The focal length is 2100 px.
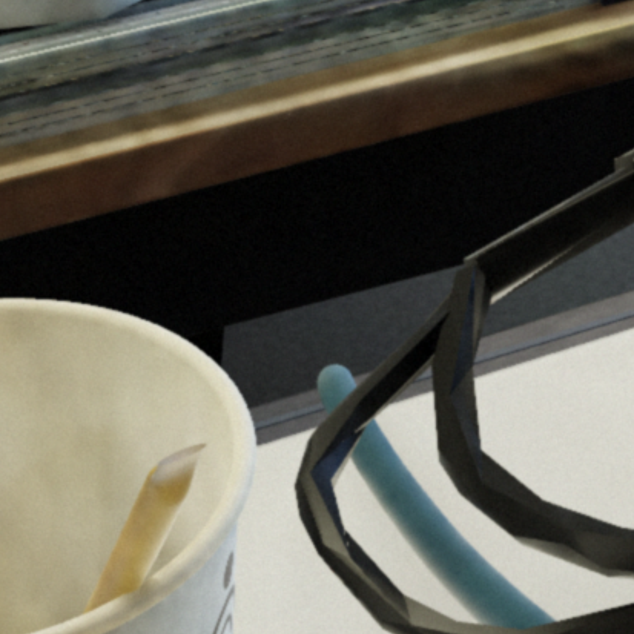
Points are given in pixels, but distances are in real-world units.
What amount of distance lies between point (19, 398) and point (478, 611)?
0.08 metres

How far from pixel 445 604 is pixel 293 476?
0.06 m

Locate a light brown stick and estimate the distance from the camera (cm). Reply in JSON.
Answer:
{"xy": [134, 541], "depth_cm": 26.6}

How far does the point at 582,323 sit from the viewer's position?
209.1cm

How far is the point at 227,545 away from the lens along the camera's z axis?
0.30 meters

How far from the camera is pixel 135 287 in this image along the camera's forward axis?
2.994 ft

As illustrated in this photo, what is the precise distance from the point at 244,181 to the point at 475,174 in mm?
114

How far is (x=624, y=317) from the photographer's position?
209.1cm

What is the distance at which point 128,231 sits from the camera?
89.7cm

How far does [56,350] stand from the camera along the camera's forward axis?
1.129 ft

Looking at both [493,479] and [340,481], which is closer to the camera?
[493,479]

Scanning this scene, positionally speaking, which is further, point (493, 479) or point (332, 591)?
point (332, 591)

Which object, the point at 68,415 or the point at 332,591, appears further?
the point at 332,591

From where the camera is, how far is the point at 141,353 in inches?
13.22

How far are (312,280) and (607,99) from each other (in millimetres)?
160

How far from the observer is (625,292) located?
2.13 m

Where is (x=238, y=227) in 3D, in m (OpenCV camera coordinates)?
(-0.034, -0.039, 0.919)

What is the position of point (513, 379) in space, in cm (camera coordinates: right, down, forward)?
(4.8, 1.6, 51.7)
